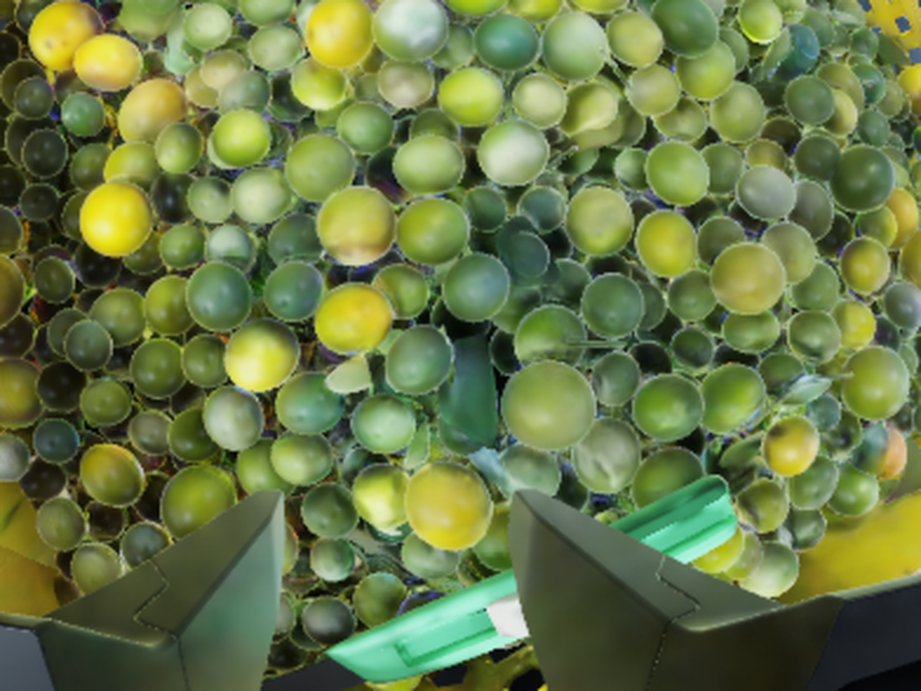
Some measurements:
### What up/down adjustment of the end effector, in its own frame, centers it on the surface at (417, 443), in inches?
It's 0.9in down.

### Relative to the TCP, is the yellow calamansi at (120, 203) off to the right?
No.

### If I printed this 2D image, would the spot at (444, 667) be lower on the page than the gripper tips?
Yes.

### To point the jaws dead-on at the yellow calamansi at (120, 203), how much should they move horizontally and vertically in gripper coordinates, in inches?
Go 3.4in to the left and 2.0in up.

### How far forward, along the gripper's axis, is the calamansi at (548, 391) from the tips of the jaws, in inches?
Approx. 2.9in.

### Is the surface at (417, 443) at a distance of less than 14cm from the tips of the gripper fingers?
Yes.

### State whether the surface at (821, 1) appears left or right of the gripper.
Should be right.

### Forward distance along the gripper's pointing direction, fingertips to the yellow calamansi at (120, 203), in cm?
About 11.7cm along the axis.

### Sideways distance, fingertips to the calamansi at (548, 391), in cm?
Probably 4.7cm to the right.

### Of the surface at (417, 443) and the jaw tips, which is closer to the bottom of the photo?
The jaw tips are closer to the bottom edge than the surface at (417, 443).

